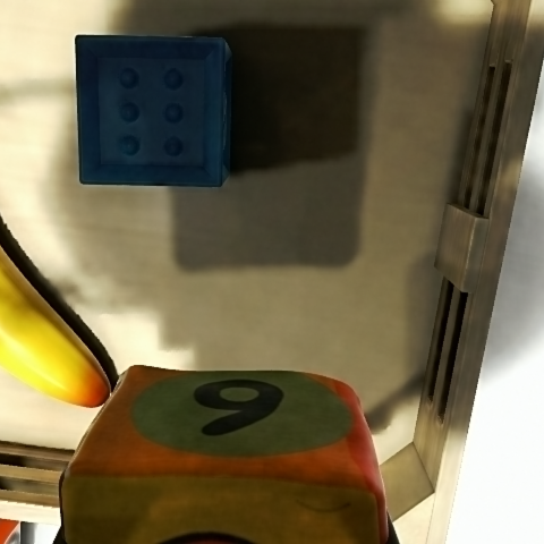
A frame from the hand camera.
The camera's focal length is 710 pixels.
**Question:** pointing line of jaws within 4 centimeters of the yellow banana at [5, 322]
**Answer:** Nope

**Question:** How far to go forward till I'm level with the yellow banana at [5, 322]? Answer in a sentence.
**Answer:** The yellow banana at [5, 322] lies ahead of the gripper tips, along the gripper axis, by 11 centimeters.

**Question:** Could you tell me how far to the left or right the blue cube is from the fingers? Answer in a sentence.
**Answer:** Measured left/right from the fingertips, the blue cube sits 2 centimeters to the left.

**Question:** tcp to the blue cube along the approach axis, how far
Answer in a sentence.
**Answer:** The axial distance from the jaws to the blue cube is 10 centimeters.

